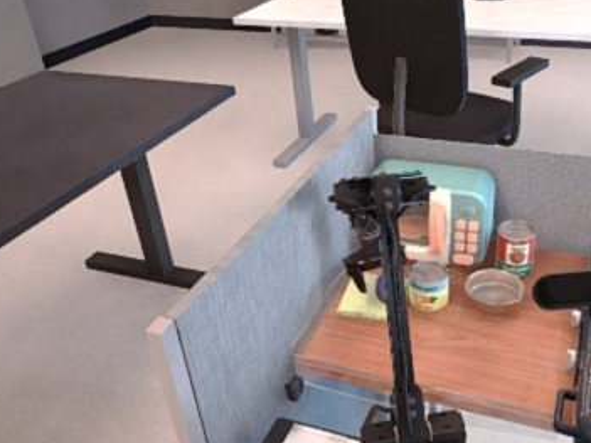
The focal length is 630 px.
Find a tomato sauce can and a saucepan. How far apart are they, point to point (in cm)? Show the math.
Tomato sauce can: pixel (517, 245), depth ≈ 106.1 cm
Saucepan: pixel (500, 300), depth ≈ 104.5 cm
Offset in the image plane ≈ 9.7 cm
Depth offset = 106.1 - 104.5 = 1.6 cm
Distance = √(offset in the image plane² + depth offset²) = √(9.7² + 1.6²) = 9.8 cm
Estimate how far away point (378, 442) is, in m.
0.625
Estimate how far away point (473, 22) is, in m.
2.441
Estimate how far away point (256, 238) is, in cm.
81.2
